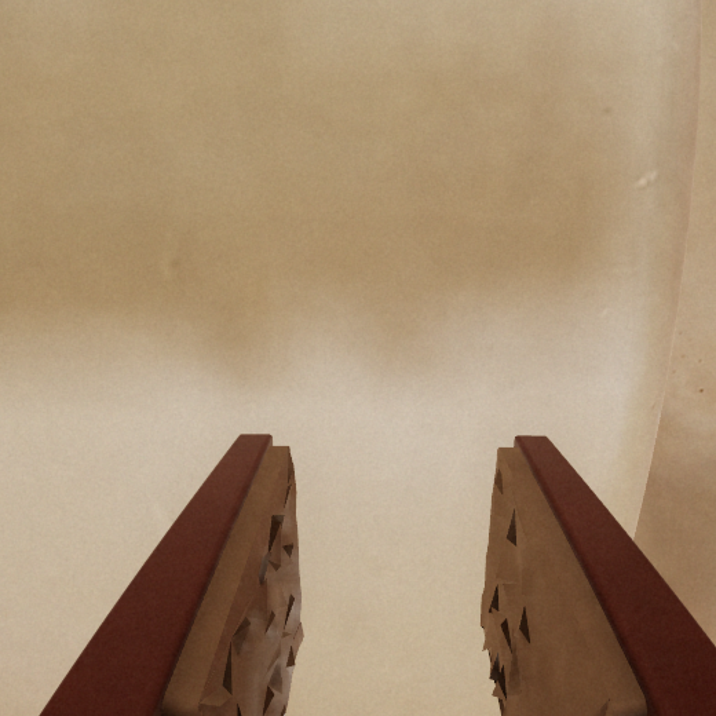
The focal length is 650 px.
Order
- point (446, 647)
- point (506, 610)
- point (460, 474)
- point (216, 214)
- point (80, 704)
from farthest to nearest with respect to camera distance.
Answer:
point (446, 647) → point (460, 474) → point (216, 214) → point (506, 610) → point (80, 704)

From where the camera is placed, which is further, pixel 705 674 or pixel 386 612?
pixel 386 612

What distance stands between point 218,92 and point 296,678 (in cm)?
13.9

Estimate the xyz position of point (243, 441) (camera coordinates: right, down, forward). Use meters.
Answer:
(-0.012, 0.008, 0.064)

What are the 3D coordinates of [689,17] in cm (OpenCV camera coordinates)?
(5.7, -6.3, 9.6)

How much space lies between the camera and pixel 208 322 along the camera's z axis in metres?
0.114

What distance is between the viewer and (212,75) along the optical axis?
0.315 feet

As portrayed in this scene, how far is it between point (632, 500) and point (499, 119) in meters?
0.091

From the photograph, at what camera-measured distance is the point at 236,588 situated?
0.039 m

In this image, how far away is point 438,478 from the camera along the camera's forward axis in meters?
0.131

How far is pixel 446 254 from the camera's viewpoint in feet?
0.364

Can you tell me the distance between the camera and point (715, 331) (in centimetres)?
22.8

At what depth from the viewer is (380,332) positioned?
11.7 cm

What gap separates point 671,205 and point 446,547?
86mm

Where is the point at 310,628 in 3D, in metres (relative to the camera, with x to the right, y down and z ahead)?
(-0.012, 0.065, 0.148)

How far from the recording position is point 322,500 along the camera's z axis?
13.1 cm

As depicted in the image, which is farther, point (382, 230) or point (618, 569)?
point (382, 230)

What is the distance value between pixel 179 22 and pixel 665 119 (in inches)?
3.23

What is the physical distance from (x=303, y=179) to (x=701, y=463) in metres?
0.221

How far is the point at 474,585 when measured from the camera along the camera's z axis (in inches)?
5.70

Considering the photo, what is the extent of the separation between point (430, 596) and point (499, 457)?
9.4 centimetres

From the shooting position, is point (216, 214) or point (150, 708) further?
point (216, 214)

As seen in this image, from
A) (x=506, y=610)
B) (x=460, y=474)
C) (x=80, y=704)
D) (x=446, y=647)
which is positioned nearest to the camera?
(x=80, y=704)
